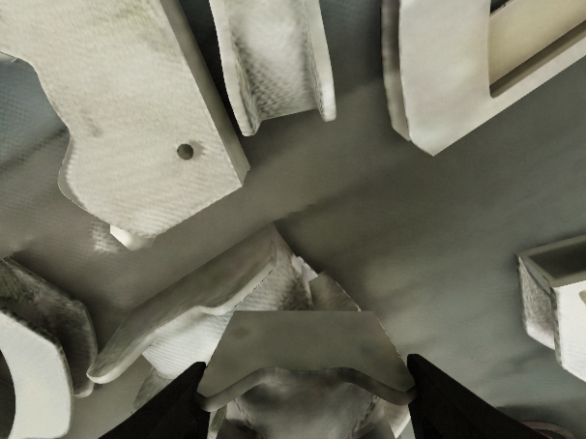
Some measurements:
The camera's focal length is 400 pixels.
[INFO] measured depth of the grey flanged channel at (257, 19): 12.0 centimeters
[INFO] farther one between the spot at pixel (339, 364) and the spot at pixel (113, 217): the spot at pixel (113, 217)
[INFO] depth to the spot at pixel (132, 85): 13.8 centimeters
